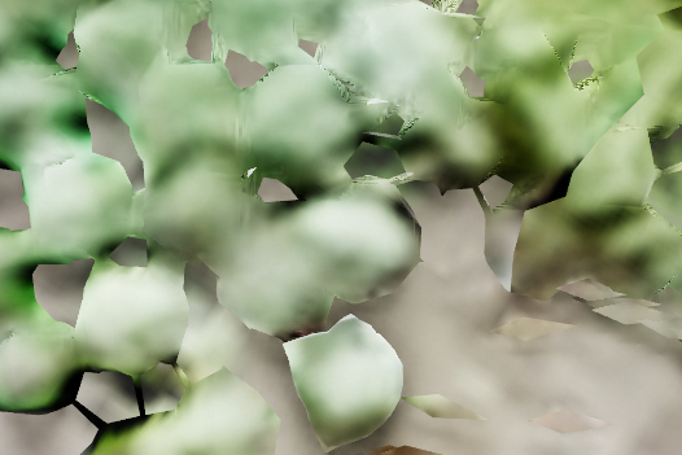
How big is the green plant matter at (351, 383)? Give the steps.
True span ≈ 1.1 cm
Endpoints: (328, 330), (372, 431)
Span in the image = √((372 − 328)² + (431 − 330)²) = 110 px
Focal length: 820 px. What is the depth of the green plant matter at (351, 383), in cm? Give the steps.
Depth = focal length × true span / span in the image = 820 × 1.1 / 110 = 8.2 cm
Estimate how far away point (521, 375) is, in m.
0.093
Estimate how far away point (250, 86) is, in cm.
9.5
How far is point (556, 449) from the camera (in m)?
0.093
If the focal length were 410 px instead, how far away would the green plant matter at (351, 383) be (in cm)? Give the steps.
Depth = focal length × true span / span in the image = 410 × 1.1 / 110 = 4.1 cm
